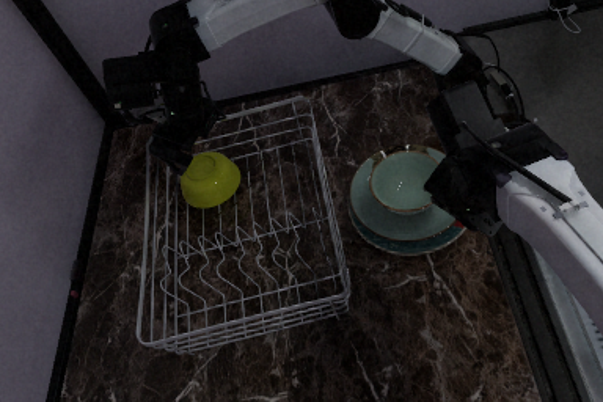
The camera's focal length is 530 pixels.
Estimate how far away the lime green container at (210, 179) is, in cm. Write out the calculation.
Physical size ≈ 10.7 cm
Endpoints: (193, 206), (226, 157)
Size in pixels = sqrt((226 - 193)^2 + (206 - 157)^2) = 59 px
Distance = focal length * physical size / size in pixels = 530 * 10.7 / 59 = 96.1 cm
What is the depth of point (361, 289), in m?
0.846
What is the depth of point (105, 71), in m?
0.712
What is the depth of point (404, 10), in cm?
79.7
